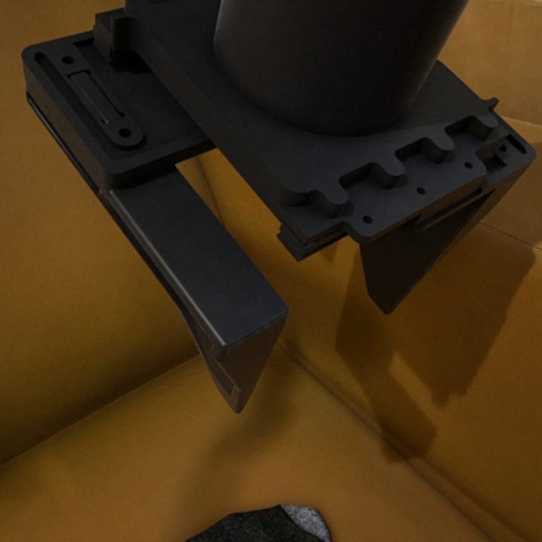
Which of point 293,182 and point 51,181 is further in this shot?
point 51,181

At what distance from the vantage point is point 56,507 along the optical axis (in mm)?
545

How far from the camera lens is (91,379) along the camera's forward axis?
0.630m

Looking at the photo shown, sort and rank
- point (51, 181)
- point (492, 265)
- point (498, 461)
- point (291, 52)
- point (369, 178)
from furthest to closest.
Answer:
point (51, 181) → point (498, 461) → point (492, 265) → point (369, 178) → point (291, 52)

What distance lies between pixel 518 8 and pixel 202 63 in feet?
1.254

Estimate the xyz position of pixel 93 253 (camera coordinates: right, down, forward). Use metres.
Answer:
(-0.168, -0.017, 0.601)

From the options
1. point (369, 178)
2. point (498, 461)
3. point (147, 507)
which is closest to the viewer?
point (369, 178)

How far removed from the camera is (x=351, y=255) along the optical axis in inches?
17.64

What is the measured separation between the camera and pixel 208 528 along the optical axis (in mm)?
479

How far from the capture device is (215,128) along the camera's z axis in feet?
0.519

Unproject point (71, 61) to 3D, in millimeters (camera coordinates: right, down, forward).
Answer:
(-56, -59, 178)

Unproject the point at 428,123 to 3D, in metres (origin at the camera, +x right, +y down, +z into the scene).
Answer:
(0.042, -0.040, 0.171)

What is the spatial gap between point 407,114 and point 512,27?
0.362 metres

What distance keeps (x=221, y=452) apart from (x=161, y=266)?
43.2 centimetres

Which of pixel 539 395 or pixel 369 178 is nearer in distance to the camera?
pixel 369 178

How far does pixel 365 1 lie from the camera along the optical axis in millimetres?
128

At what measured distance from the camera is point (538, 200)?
0.321 m

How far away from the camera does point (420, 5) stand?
0.427 ft

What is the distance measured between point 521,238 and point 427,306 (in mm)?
99

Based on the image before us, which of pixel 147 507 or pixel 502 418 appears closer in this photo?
pixel 502 418

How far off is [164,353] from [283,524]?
24.1 cm

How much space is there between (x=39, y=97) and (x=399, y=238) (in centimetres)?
13.2

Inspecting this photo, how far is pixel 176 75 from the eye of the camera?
0.162m
